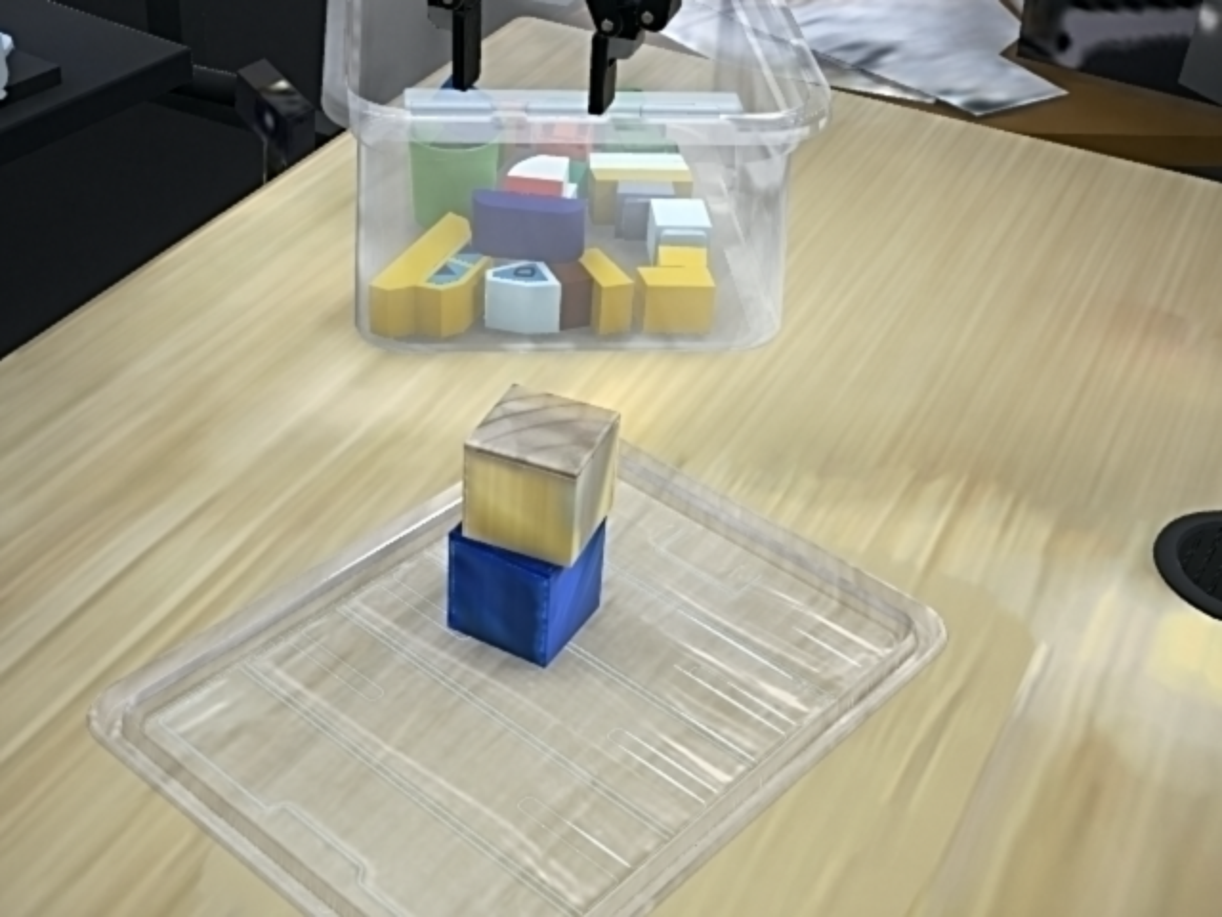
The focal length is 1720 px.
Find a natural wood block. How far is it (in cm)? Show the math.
Pixel: (550, 474)
Opposite edges: (517, 551), (560, 395)
Size in the image = √((560 - 517)² + (551 - 395)²) = 162 px
Physical size ≈ 6.8 cm
Distance from the camera = focal length · physical size / size in the image = 1720 · 6.8 / 162 = 72.2 cm
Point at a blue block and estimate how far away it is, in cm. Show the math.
Pixel: (514, 591)
Opposite edges: (447, 587), (601, 593)
Size in the image = √((601 - 447)² + (593 - 587)²) = 154 px
Physical size ≈ 7.0 cm
Distance from the camera = focal length · physical size / size in the image = 1720 · 7.0 / 154 = 78.2 cm
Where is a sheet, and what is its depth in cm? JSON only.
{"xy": [837, 73], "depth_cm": 134.9}
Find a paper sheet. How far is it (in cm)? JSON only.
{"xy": [942, 67], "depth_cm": 135.7}
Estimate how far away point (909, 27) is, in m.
1.431
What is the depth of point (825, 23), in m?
1.426
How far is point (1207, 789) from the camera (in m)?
0.706
